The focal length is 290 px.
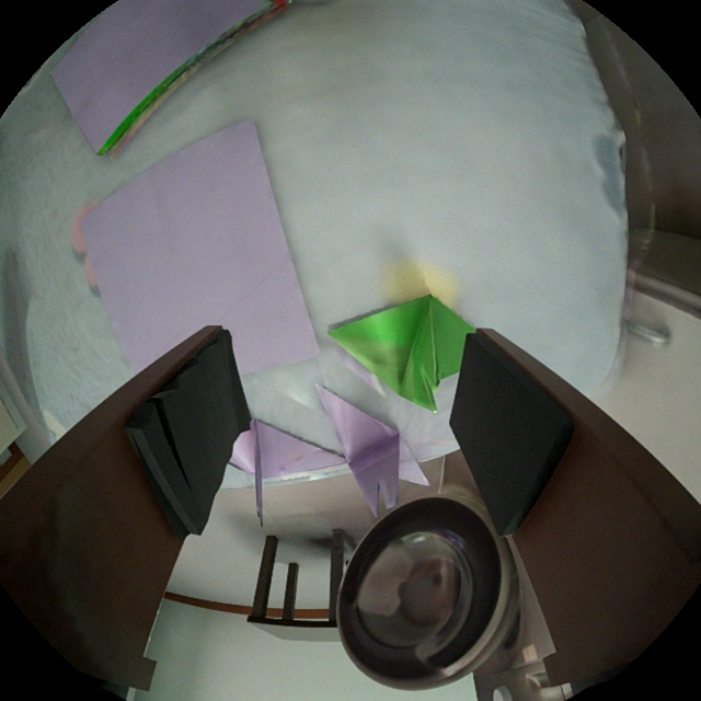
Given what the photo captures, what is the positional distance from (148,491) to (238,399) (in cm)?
3.4

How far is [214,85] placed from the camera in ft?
0.354

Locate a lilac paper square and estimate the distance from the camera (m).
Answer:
(220, 199), 0.138 m

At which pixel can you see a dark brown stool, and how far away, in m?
(262, 622), 0.674 m

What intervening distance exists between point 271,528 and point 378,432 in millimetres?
1156

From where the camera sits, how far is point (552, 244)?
15.0cm

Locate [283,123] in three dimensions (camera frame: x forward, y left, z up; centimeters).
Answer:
(12.3, 3.7, 12.6)

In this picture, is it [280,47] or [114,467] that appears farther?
[280,47]

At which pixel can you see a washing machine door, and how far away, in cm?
[431,573], 54.4 cm

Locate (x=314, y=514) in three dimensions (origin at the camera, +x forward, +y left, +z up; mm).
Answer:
(992, 138, -633)

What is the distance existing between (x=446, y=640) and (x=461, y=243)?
2.011 feet

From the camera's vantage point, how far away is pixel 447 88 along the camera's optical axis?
11.2 cm

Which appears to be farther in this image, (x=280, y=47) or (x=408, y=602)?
(x=408, y=602)

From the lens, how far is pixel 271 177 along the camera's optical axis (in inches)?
5.37

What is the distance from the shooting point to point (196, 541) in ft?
3.785

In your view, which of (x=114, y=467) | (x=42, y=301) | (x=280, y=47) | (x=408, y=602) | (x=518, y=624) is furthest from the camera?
(x=408, y=602)

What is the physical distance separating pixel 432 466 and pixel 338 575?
55.9 cm

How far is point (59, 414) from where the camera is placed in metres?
0.208

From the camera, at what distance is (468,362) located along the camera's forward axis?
0.060 m

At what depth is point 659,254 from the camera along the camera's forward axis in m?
0.197
